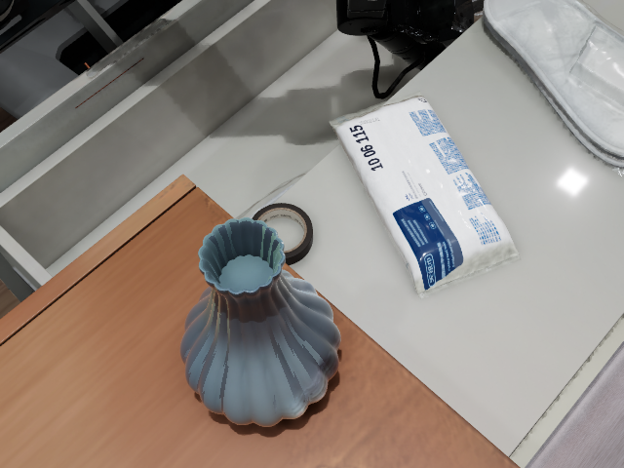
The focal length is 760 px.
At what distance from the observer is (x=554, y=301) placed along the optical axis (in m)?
0.698

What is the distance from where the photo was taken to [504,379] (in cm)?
66.2

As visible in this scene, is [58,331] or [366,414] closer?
[366,414]

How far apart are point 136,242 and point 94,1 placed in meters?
0.966

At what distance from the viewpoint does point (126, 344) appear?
53.0cm

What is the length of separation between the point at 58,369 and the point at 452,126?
0.475 m

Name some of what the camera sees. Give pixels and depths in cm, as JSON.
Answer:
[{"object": "black tape roll", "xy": [287, 213], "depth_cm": 73.9}, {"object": "ribbed vase", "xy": [270, 347], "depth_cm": 42.9}]

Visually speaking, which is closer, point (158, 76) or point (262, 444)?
point (262, 444)

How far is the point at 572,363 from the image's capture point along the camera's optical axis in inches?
26.32

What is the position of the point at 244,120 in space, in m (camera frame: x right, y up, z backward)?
(-0.096, 0.161, -1.070)

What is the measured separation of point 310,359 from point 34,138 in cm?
51.8

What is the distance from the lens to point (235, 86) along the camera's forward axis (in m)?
1.037

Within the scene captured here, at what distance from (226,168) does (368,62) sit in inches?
10.71

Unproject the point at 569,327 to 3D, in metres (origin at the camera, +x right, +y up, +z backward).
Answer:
(0.234, -0.084, -0.685)

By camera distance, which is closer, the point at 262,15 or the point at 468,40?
the point at 468,40

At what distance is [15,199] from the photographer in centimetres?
84.4

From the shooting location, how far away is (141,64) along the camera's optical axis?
893 millimetres

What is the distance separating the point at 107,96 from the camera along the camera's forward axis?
0.881 metres
